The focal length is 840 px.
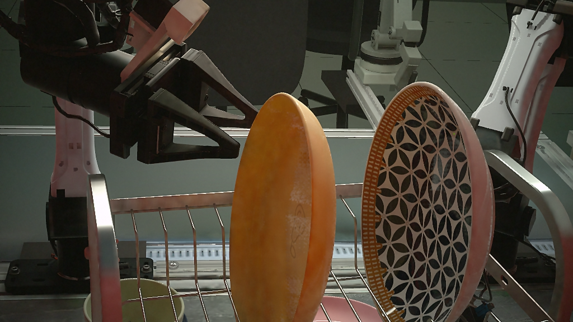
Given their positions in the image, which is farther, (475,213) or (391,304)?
(391,304)

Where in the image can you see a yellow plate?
(278, 184)

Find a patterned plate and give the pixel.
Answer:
(430, 213)

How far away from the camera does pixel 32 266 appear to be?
1.19 metres

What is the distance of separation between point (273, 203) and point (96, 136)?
1.01 meters

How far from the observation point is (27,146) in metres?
1.57

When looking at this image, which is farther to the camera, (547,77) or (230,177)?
(230,177)

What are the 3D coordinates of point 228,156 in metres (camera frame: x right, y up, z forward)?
(-0.047, 0.004, 0.685)

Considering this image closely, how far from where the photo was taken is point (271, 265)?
26.92 inches

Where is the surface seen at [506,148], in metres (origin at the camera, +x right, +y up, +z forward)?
(0.265, 0.015, 1.018)

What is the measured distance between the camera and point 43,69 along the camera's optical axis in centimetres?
71.2

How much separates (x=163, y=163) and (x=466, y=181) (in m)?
0.97

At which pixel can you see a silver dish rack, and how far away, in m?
[102,232], 0.515 m

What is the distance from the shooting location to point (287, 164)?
0.67 meters

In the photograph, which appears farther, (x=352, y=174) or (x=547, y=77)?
(x=352, y=174)

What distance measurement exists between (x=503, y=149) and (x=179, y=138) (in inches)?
30.78

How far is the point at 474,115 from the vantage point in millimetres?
1051

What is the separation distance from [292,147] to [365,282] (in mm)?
146

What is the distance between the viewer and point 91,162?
1077 millimetres

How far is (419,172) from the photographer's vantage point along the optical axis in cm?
71.5
